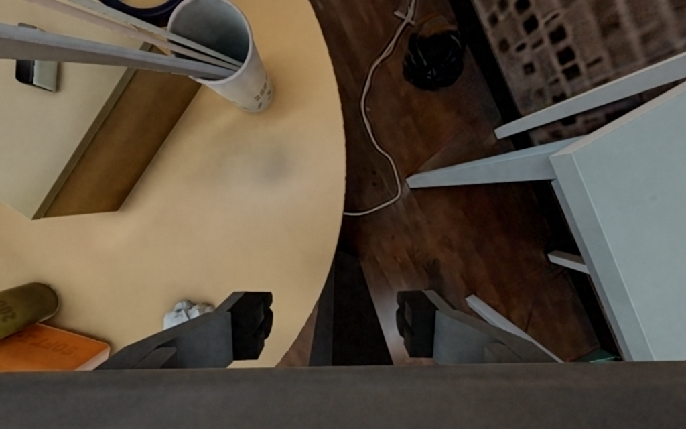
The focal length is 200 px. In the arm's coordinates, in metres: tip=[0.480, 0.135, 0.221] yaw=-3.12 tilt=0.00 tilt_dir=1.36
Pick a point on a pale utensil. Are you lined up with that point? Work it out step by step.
Pale utensil: at (15, 33)
Where the gripper would land: (336, 223)
Error right in the image ≈ -0.190 m
Error up in the image ≈ 0.140 m
Image right, in the arm's axes = (cos(yaw), sin(yaw)) = (cos(-3.12), sin(-3.12)) = (-1.000, -0.022)
Image up, in the arm's axes = (-sin(yaw), cos(yaw)) = (0.022, -1.000)
Move = error right × image right + error up × image up = -0.190 × (-1.000, -0.022) + 0.140 × (0.022, -1.000) = (0.193, -0.136) m
Goal = tip + move = (0.480, 0.135) + (0.193, -0.136) = (0.673, -0.001) m
Length of the move = √(0.193² + (-0.136)²) = 0.236 m
Lined up (within 0.02 m)? 0.236 ≥ 0.02, so no
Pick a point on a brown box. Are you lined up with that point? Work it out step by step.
Brown box: at (151, 104)
Where the gripper would land: (336, 223)
Error right in the image ≈ -0.222 m
Error up in the image ≈ 0.150 m
Image right, in the arm's axes = (cos(yaw), sin(yaw)) = (cos(-3.12), sin(-3.12)) = (-1.000, -0.022)
Image up, in the arm's axes = (-sin(yaw), cos(yaw)) = (0.022, -1.000)
Move = error right × image right + error up × image up = -0.222 × (-1.000, -0.022) + 0.150 × (0.022, -1.000) = (0.225, -0.145) m
Goal = tip + move = (0.480, 0.135) + (0.225, -0.145) = (0.705, -0.010) m
Length of the move = √(0.225² + (-0.145)²) = 0.268 m
Lined up (within 0.02 m)? 0.268 ≥ 0.02, so no
